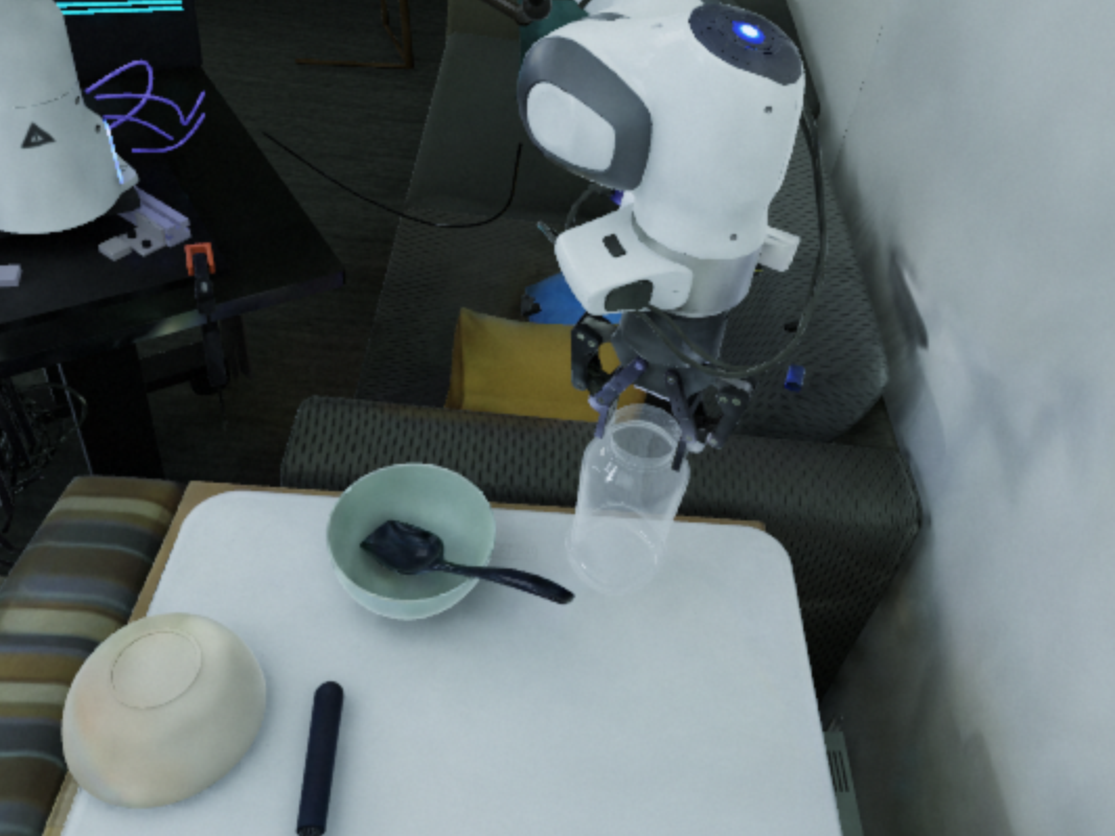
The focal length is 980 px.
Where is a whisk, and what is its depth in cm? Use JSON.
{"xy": [333, 703], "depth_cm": 79.6}
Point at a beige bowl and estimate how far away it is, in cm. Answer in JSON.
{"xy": [122, 711], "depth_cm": 71.7}
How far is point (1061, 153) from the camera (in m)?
0.975
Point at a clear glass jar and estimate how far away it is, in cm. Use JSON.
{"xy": [636, 521], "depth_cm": 76.8}
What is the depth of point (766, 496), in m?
1.144
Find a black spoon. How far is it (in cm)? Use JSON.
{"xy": [383, 544], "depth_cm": 92.2}
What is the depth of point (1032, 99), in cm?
104.3
